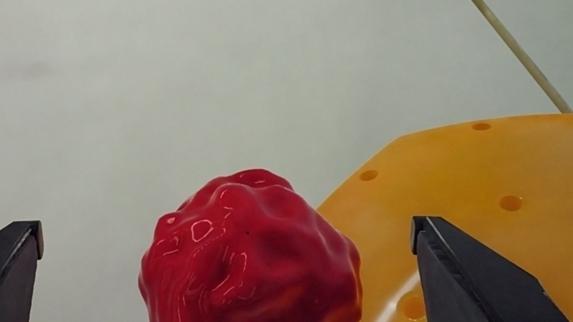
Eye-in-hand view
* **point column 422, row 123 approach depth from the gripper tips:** 10.9in.
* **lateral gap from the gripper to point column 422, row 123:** 4.2in to the right.
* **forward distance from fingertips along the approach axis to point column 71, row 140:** 11.2in.
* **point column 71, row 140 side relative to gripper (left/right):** Left.
